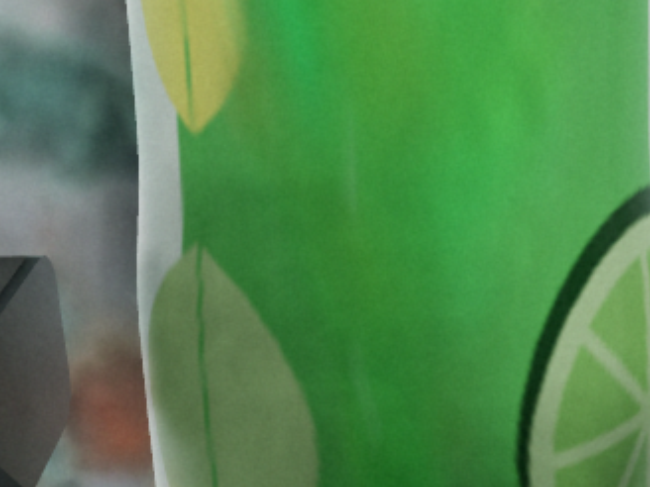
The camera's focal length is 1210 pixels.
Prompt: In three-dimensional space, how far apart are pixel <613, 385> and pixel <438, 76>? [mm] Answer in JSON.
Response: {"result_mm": 36}

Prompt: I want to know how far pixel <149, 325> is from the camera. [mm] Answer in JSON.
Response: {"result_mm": 126}

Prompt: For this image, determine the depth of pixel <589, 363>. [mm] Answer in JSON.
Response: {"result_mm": 113}

